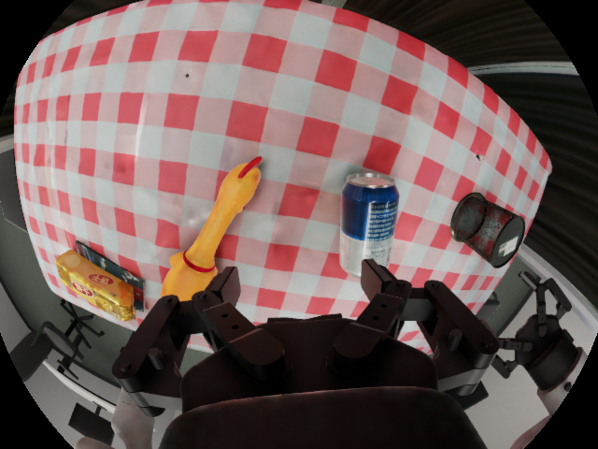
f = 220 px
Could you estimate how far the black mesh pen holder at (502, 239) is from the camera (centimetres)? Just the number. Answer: 20.0
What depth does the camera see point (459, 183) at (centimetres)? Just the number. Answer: 26.1
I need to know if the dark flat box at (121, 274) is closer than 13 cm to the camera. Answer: no
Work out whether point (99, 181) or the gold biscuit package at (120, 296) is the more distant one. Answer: gold biscuit package at (120, 296)
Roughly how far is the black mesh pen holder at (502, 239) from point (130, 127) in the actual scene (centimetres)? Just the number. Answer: 50.1
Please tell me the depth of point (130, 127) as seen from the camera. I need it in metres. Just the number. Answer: 0.199
